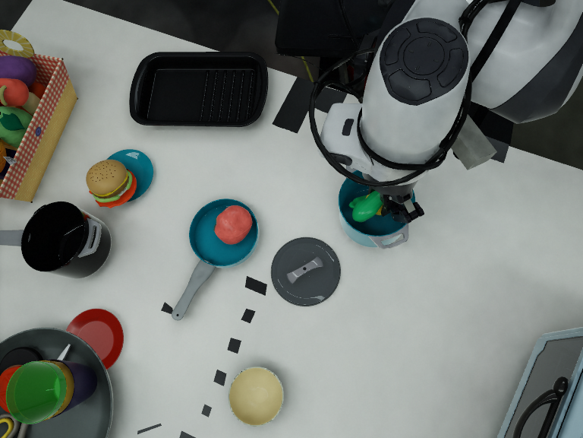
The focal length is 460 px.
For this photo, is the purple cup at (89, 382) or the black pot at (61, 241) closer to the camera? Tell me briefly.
The purple cup, it seems.
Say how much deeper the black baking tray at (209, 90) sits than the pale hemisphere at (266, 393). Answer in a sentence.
I'd say 6.9 in.
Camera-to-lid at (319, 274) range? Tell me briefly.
28.8 in.
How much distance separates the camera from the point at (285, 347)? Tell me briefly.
28.1 in.
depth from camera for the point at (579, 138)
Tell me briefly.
60.7 in, roughly.
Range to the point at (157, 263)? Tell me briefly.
Roughly 30.6 in from the viewpoint.
